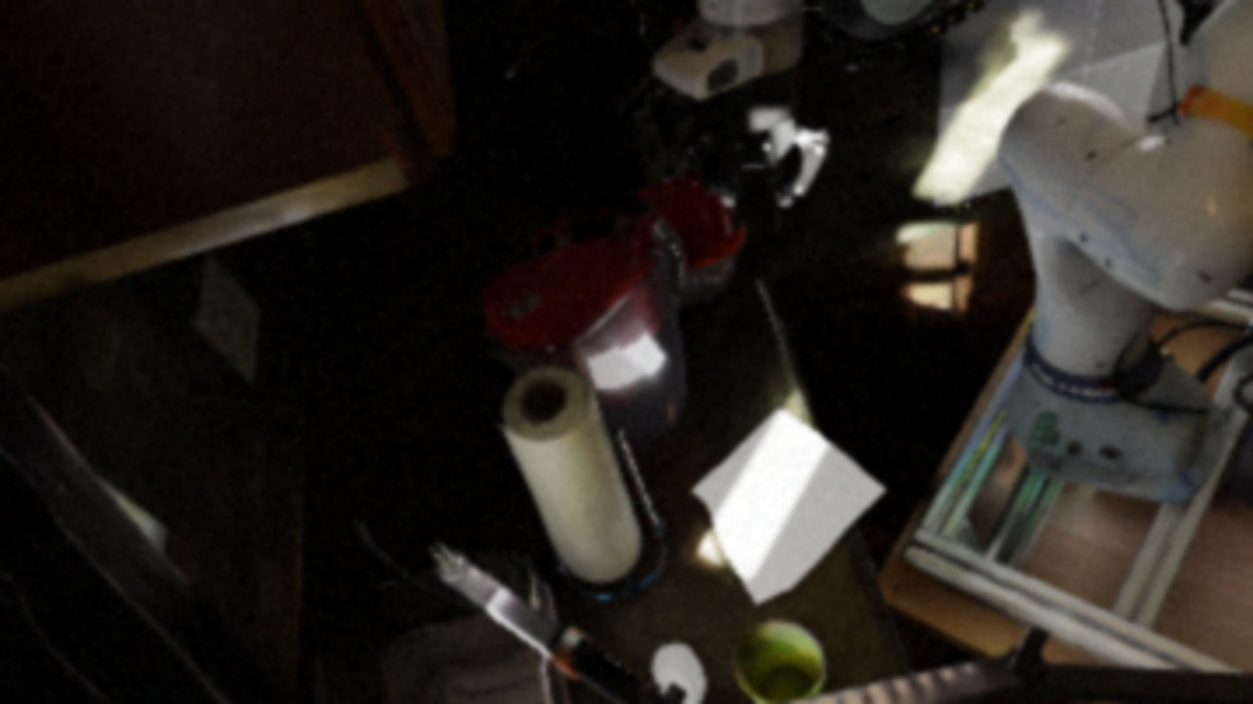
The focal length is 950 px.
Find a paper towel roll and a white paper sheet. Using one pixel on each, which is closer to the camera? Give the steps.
Paper towel roll: pixel (565, 425), depth ≈ 79.2 cm
White paper sheet: pixel (778, 467), depth ≈ 105.4 cm
Depths: 79.2 < 105.4
Closer to the camera: paper towel roll
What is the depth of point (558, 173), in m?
1.321
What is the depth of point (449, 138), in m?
0.667
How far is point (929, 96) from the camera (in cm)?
133.6
